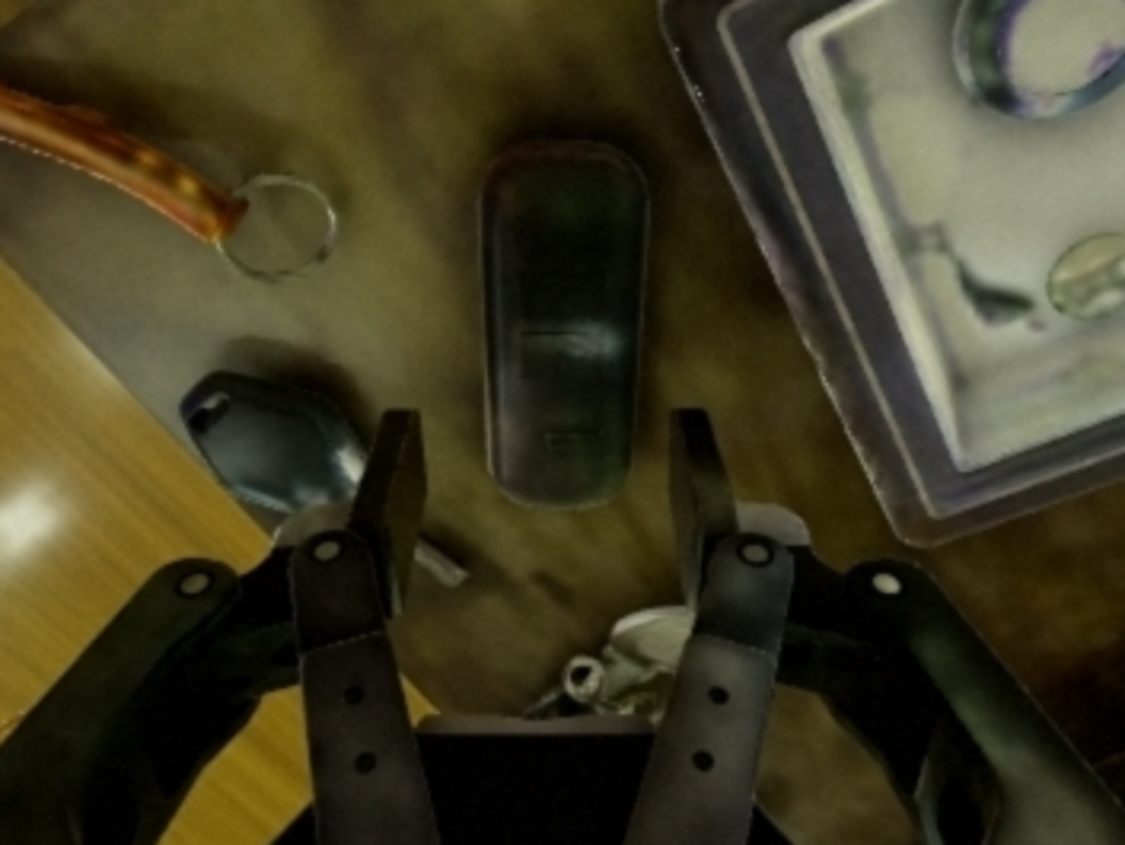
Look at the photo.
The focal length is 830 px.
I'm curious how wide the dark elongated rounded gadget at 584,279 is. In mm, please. about 36 millimetres
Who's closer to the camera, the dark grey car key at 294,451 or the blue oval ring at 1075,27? the blue oval ring
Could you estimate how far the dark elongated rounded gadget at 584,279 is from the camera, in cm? about 17.6 centimetres
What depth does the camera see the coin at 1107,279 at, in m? about 0.183 metres
